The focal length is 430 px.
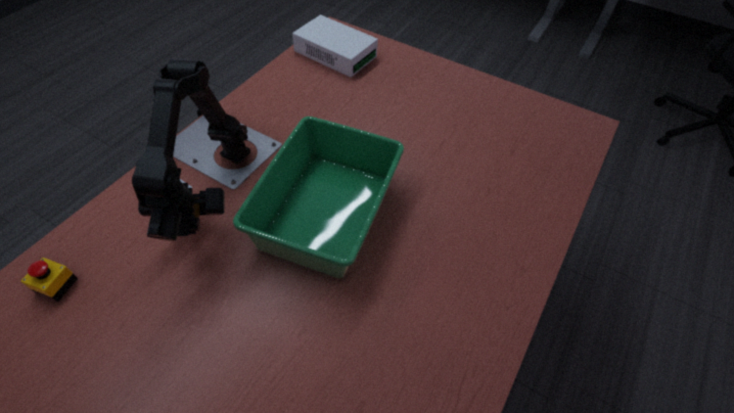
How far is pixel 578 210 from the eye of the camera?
120.3cm

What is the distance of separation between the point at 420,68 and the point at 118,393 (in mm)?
1336

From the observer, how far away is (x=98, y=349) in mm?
897

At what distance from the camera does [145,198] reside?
0.848 meters

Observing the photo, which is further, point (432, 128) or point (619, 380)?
point (619, 380)

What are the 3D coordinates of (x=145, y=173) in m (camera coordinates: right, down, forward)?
(-0.420, -0.062, 0.805)

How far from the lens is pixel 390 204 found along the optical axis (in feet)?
3.894

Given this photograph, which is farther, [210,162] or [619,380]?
[619,380]

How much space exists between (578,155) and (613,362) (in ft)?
2.964

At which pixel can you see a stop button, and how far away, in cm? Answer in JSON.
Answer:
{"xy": [56, 282], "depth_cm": 93.8}

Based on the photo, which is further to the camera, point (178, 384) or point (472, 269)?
point (472, 269)

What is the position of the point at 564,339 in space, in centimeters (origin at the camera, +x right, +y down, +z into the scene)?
(79.2, 53.5, 174.8)

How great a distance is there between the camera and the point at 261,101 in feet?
4.700

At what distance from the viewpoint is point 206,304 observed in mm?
975

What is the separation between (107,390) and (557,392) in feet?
4.903

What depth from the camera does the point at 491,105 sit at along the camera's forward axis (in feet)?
4.824

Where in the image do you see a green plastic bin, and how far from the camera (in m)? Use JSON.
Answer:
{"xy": [298, 210], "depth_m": 1.153}

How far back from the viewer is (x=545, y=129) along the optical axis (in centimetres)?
140.6

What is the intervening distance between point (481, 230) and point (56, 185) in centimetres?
210.0
